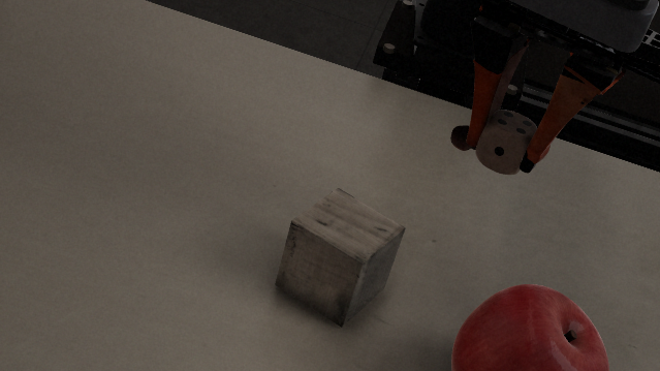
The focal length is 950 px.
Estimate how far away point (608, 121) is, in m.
0.88
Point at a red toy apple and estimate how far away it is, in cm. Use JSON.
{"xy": [508, 362], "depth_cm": 46.0}
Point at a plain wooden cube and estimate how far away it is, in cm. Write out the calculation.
Pixel: (347, 249)
Edge pixels: (307, 305), (367, 204)
Size in the image = √((367 − 307)² + (305 − 204)²) = 117 px
Actual size ≈ 6.7 cm
Distance = focal length × actual size ÷ size in the image = 950 × 6.7 ÷ 117 = 54.4 cm
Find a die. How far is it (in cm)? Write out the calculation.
Pixel: (512, 136)
Edge pixels: (493, 170), (516, 112)
Size in the image = √((516 − 493)² + (170 − 112)²) = 62 px
Actual size ≈ 3.6 cm
Distance = focal length × actual size ÷ size in the image = 950 × 3.6 ÷ 62 = 55.2 cm
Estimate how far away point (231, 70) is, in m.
0.72
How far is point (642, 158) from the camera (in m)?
0.89
